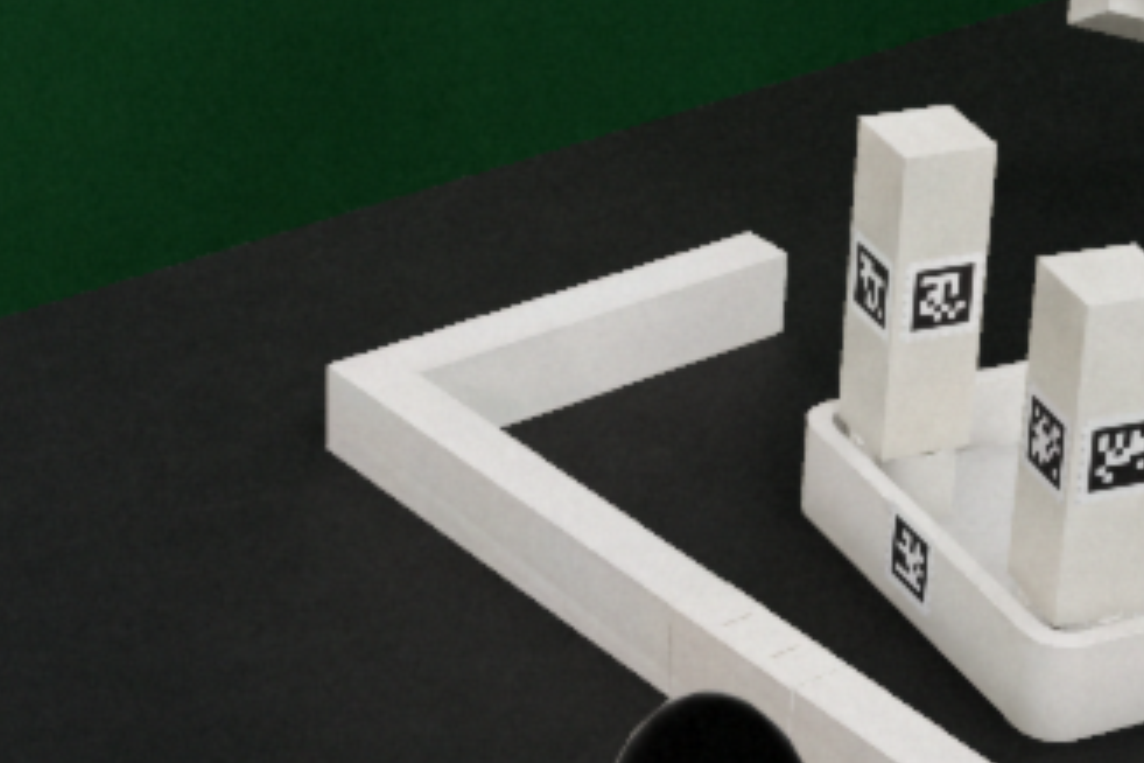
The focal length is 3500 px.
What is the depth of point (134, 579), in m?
1.018
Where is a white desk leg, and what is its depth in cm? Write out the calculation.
Position in the image: (1124, 295)
Endpoints: (1077, 622), (1115, 245)
Size in pixels = sqrt((1115 - 1077)^2 + (622 - 245)^2) = 379 px
Physical size: about 10.6 cm
Distance = focal length * physical size / size in pixels = 3500 * 10.6 / 379 = 97.9 cm
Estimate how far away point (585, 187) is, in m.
1.278
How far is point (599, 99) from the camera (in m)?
2.306
